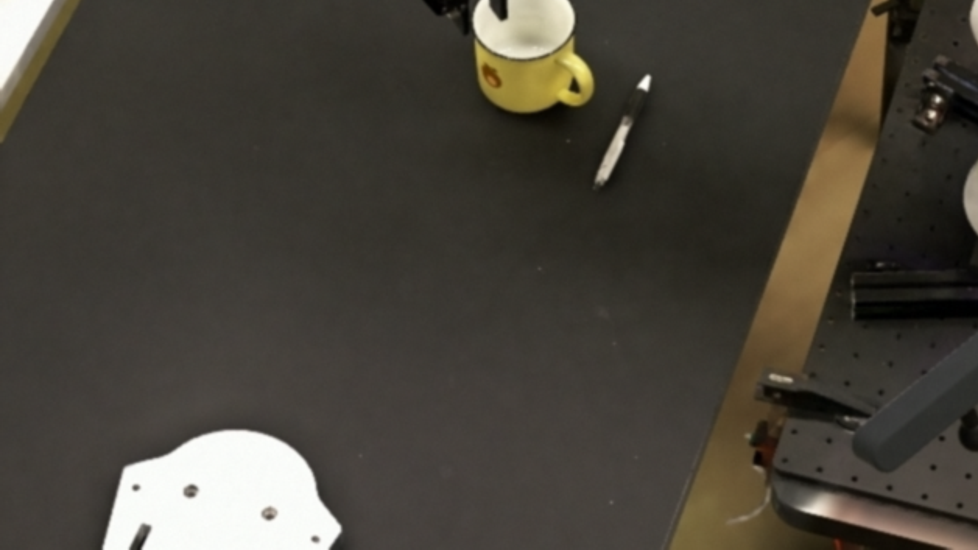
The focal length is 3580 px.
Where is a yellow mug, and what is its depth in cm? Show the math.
Pixel: (511, 78)
Opposite edges: (476, 53), (572, 39)
Span in pixels = √((572 - 476)² + (53 - 39)²) = 97 px
Actual span ≈ 8.9 cm
Depth = focal length · actual span / span in pixels = 3580 · 8.9 / 97 = 328.5 cm
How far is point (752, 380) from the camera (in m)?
3.945
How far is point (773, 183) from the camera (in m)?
3.185
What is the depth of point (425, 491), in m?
2.982
